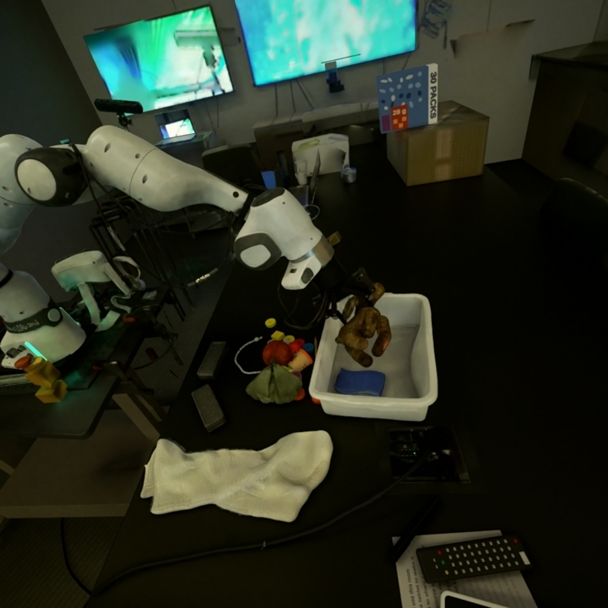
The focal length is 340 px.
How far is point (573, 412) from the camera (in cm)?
70.6
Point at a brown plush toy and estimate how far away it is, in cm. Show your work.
Location: (368, 323)
Edge pixels: (346, 349), (378, 311)
Apparent size = √((378 − 346)² + (349 − 311)²) = 50 px
True size ≈ 11.5 cm
Depth = focal length × true size / apparent size = 340 × 11.5 / 50 = 78.2 cm
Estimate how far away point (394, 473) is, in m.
0.68
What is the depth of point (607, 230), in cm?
100.7
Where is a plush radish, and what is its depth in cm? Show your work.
Location: (278, 391)
Edge pixels: (266, 403), (291, 349)
Apparent size = √((291 − 266)² + (403 − 349)²) = 60 px
True size ≈ 15.2 cm
Depth = focal length × true size / apparent size = 340 × 15.2 / 60 = 86.1 cm
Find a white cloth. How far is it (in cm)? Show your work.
Location: (244, 487)
Edge pixels: (143, 484), (325, 475)
Apparent size = √((325 − 143)² + (484 − 475)²) = 182 px
True size ≈ 39.5 cm
Depth = focal length × true size / apparent size = 340 × 39.5 / 182 = 73.8 cm
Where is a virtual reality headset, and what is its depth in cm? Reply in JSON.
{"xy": [69, 273], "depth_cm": 99.8}
